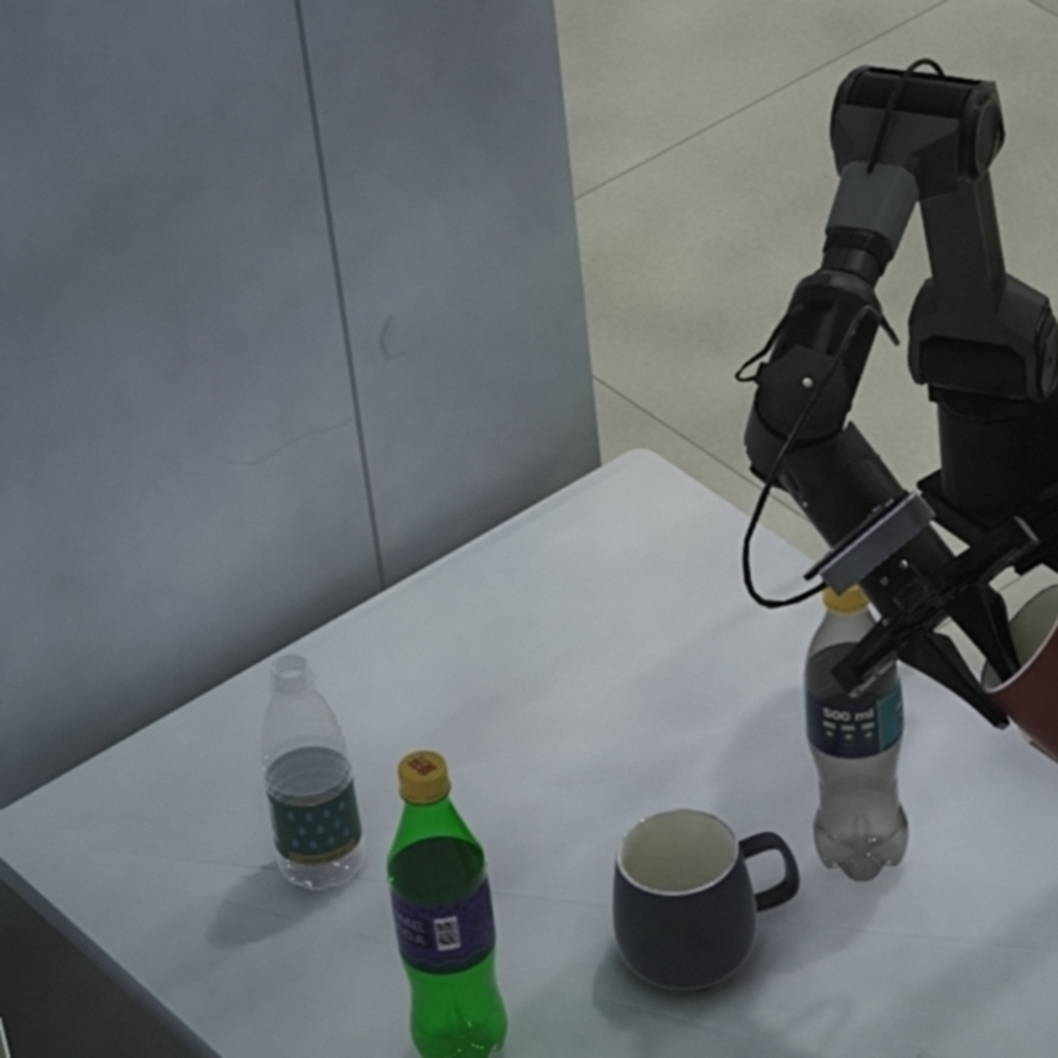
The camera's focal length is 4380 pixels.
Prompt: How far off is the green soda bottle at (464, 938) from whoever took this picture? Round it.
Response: 9 ft

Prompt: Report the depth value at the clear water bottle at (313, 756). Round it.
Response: 9 ft

